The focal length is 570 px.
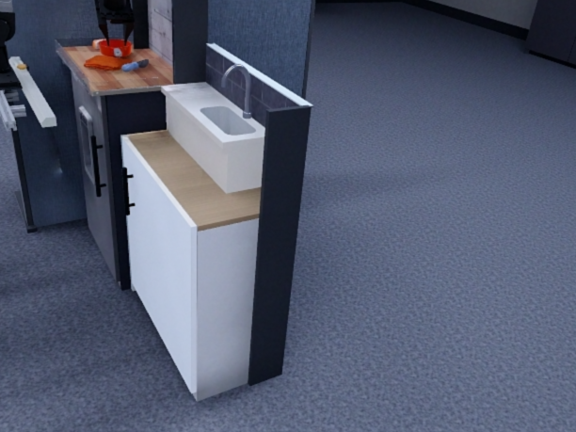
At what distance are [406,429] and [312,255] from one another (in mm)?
712

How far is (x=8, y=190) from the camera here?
2084mm

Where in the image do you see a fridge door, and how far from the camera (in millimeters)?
(105,234), 1624 millimeters

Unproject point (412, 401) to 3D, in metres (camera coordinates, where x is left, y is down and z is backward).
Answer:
(-0.304, 0.452, -1.375)

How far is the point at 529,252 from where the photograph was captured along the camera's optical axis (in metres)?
2.016

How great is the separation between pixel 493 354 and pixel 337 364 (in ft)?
1.455

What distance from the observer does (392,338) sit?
61.62 inches

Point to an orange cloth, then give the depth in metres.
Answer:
(104, 64), 1.482 metres

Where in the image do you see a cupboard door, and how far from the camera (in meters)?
(162,243), 1.269 meters

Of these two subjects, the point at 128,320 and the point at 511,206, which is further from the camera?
the point at 511,206

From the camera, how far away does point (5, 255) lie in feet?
5.720

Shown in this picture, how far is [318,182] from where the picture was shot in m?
2.358

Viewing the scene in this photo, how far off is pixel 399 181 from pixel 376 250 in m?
0.587

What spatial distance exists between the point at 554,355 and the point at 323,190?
1.066 meters

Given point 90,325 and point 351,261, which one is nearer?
point 90,325

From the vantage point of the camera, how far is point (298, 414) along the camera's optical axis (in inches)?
51.67

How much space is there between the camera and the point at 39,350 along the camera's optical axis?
1418 millimetres

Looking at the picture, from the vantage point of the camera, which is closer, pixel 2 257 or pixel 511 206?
pixel 2 257

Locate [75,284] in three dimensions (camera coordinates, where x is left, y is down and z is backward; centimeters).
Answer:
(61.8, 20.0, -165.1)

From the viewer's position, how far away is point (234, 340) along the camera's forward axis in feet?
4.213
